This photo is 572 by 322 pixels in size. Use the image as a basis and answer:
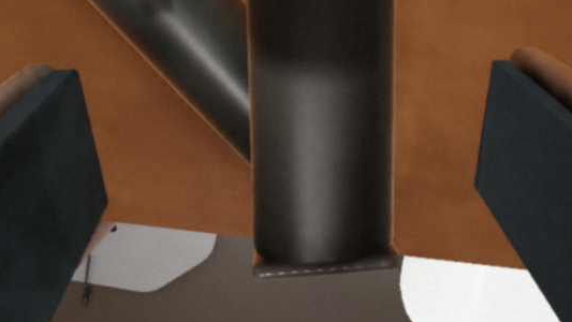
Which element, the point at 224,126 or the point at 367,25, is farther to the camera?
the point at 224,126

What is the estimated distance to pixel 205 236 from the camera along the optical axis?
109.4cm

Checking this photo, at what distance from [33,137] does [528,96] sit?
0.185 feet

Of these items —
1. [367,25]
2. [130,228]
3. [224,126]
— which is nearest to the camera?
[367,25]

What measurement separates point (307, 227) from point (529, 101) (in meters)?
0.041

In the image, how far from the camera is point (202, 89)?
0.445ft

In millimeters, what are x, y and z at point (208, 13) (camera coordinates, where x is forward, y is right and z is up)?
(130, -18, 35)

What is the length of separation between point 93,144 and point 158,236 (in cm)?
105.1

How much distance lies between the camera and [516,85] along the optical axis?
0.066 meters

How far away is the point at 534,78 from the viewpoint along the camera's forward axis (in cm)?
6.7

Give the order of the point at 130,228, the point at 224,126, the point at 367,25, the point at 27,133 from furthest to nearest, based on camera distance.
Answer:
the point at 130,228
the point at 224,126
the point at 367,25
the point at 27,133

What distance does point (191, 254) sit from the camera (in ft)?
3.617

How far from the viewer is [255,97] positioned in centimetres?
8.9

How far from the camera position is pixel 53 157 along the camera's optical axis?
0.065 meters

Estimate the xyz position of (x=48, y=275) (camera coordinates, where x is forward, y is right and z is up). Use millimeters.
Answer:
(62, -27, -13)

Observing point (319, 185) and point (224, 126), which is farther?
point (224, 126)

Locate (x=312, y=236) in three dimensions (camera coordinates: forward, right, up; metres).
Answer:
(0.091, 0.005, -0.013)

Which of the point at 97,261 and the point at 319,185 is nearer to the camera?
the point at 319,185

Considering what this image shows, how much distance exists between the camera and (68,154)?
6.9cm

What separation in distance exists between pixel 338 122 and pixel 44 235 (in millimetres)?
45

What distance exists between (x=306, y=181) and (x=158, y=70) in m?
0.067

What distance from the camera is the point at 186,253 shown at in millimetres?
1102

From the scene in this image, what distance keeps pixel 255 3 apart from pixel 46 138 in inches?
1.52
